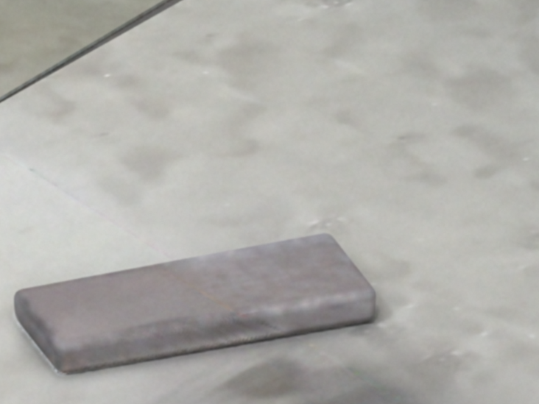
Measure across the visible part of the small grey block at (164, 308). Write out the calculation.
Physical size ≈ 16.7 cm
Opposite edges: (27, 332), (362, 274)
Size in pixels = √((362 − 27)² + (332 − 274)²) = 340 px
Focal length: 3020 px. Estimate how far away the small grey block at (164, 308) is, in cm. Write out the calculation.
Depth = focal length × physical size / size in pixels = 3020 × 16.7 / 340 = 148.3 cm
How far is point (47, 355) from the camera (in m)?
1.441
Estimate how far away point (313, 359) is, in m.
1.443
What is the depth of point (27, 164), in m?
1.630
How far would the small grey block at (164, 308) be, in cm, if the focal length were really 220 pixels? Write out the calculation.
Depth = focal length × physical size / size in pixels = 220 × 16.7 / 340 = 10.8 cm
